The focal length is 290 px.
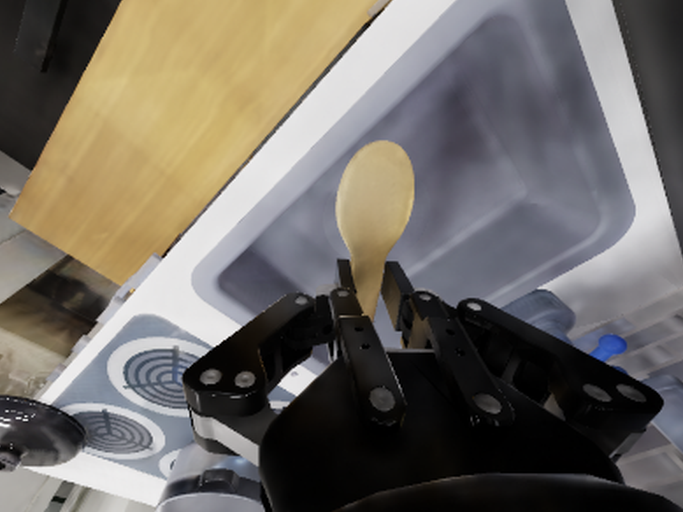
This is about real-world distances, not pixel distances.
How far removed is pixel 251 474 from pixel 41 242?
97.3cm

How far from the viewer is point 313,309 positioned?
11.3 cm

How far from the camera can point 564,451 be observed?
0.232ft

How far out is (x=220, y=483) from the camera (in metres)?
0.245

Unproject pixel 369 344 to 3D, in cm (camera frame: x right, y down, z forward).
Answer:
(0.7, 2.7, 8.7)

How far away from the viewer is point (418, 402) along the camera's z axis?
0.077m

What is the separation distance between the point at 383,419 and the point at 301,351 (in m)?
0.061

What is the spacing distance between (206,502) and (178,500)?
0.039 meters

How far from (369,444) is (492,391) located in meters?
0.035

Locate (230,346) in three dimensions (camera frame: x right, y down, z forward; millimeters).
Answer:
(-36, 29, 85)

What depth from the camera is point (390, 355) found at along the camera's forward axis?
95 millimetres

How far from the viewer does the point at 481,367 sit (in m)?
0.086

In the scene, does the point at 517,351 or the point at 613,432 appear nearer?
the point at 613,432

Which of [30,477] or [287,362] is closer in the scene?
[287,362]

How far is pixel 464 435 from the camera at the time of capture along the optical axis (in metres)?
0.070

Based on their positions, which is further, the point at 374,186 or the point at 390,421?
the point at 374,186

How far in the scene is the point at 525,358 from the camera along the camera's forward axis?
10.7 cm
